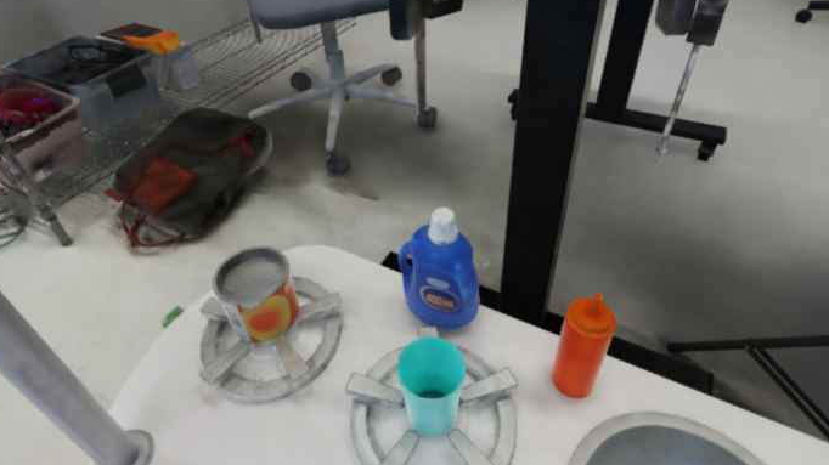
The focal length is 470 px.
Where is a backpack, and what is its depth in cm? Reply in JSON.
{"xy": [176, 190], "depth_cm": 116.3}
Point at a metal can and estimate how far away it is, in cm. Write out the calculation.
Position in the image: (259, 322)
Opposite edges: (231, 325), (297, 297)
Apparent size = sqrt((297 - 231)^2 + (325 - 297)^2) = 72 px
Real size: about 6.2 cm
Distance = focal length * real size / apparent size = 470 * 6.2 / 72 = 40.5 cm
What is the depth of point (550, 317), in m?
0.874
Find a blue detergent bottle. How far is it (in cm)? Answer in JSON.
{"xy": [451, 277], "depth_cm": 40.3}
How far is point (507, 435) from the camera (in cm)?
36.1
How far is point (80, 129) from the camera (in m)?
1.265
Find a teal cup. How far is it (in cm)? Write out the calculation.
Position in the image: (436, 373)
Opposite edges: (403, 394), (464, 378)
Apparent size = sqrt((464 - 403)^2 + (394 - 378)^2) = 63 px
Real size: about 4.7 cm
Distance = focal length * real size / apparent size = 470 * 4.7 / 63 = 35.1 cm
